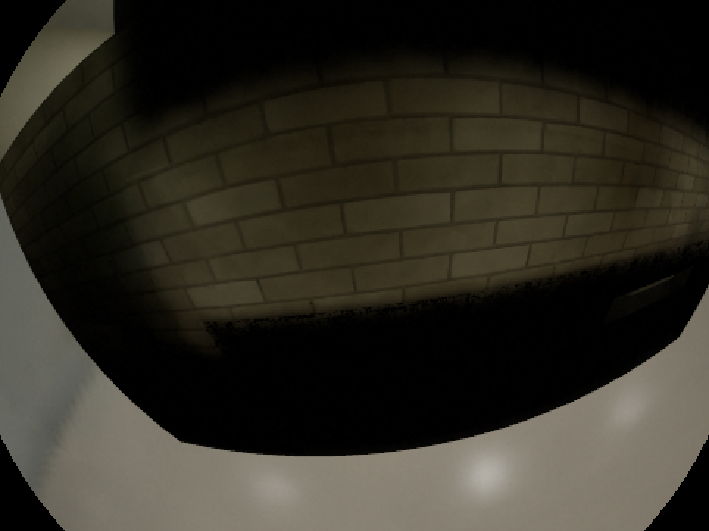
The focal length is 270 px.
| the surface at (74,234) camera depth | 47.8 centimetres. |
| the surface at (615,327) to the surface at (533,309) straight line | 65.0 centimetres. |
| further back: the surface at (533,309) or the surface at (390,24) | The surface at (533,309). |
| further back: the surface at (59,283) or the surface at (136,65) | The surface at (59,283). |
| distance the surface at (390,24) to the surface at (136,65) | 48.7 centimetres. |
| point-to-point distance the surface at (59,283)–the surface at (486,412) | 183.9 centimetres. |
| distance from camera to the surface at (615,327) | 76.7 centimetres. |
